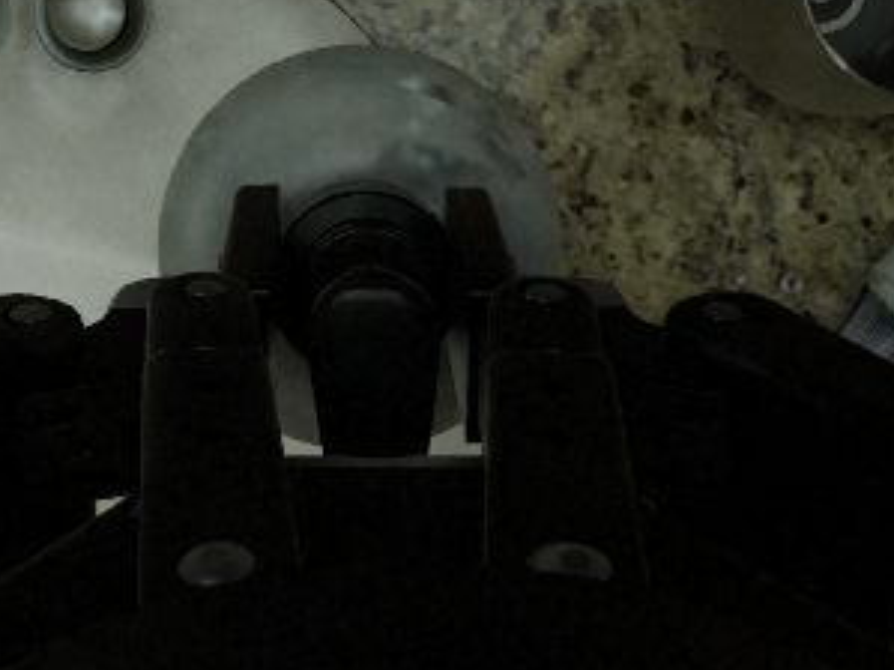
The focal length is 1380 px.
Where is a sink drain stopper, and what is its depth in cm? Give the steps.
Position in the image: (88, 25)
Opposite edges: (47, 11), (124, 11)
Size in the image = 124 - 47 = 77 px
True size ~ 3.6 cm
Depth = focal length * true size / size in the image = 1380 * 3.6 / 77 = 64.5 cm
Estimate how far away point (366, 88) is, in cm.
20.9
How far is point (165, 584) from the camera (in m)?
0.098
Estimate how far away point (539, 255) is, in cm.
21.2
